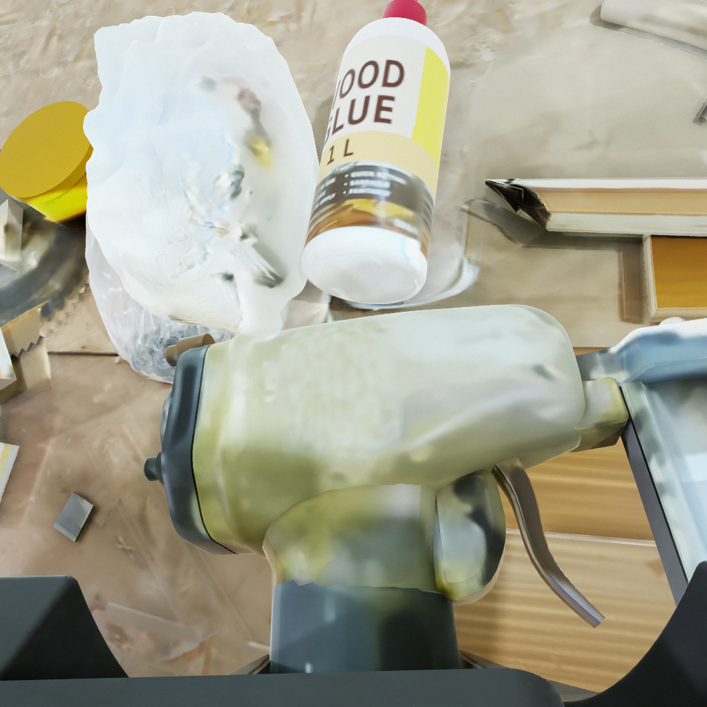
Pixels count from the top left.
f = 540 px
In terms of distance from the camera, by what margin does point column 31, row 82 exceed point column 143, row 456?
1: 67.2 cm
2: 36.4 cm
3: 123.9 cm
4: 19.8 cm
4

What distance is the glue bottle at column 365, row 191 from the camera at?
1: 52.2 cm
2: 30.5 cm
2

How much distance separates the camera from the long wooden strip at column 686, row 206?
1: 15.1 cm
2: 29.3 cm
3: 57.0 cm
2

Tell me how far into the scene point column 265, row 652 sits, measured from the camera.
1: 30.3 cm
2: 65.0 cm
1

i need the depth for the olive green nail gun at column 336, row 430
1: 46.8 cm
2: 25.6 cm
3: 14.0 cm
3

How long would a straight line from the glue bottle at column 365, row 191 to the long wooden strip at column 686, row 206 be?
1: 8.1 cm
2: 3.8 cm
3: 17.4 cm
3

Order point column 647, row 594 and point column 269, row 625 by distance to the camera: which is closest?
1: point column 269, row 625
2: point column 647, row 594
2

